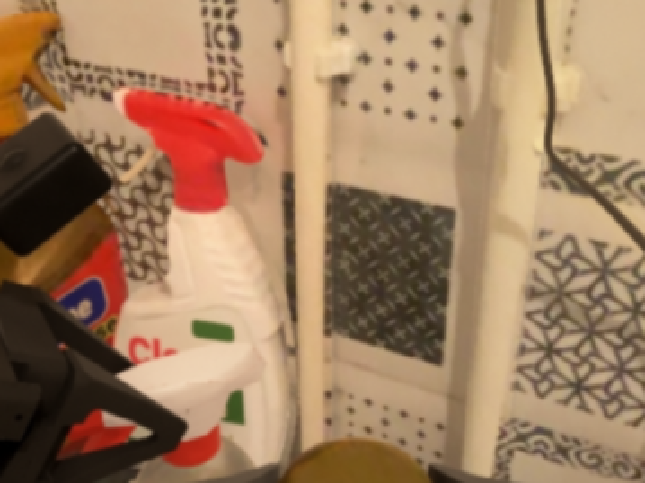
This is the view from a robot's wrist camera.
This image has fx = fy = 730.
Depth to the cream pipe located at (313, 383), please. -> 413 millimetres
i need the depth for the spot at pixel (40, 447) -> 269 millimetres
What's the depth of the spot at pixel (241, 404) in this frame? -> 423 millimetres
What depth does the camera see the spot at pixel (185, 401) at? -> 329 millimetres
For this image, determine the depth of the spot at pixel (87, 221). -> 435 millimetres
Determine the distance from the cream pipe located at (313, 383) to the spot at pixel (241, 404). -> 45 millimetres
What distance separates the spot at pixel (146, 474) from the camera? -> 362 millimetres
